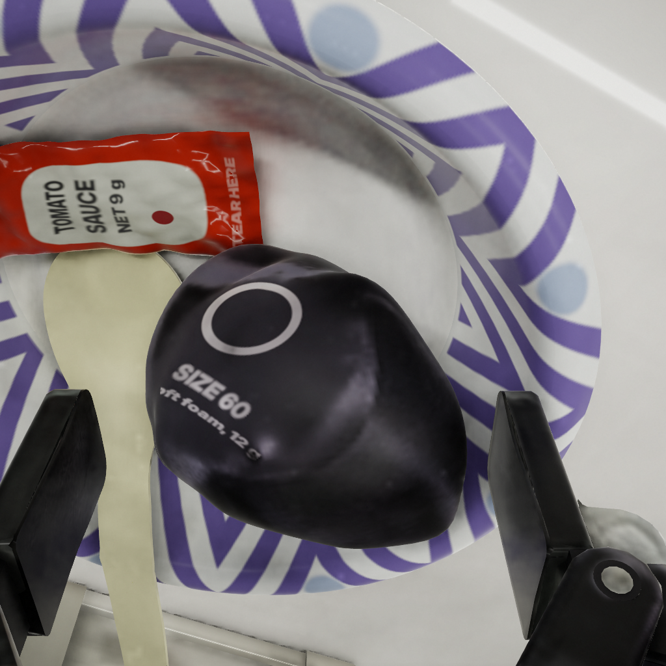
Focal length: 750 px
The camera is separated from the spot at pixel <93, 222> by 0.157 metres.
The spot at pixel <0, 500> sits 0.112 metres from the camera.
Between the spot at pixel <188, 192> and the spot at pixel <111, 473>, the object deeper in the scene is the spot at pixel <111, 473>.
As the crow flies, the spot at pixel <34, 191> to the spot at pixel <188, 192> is 0.031 metres.
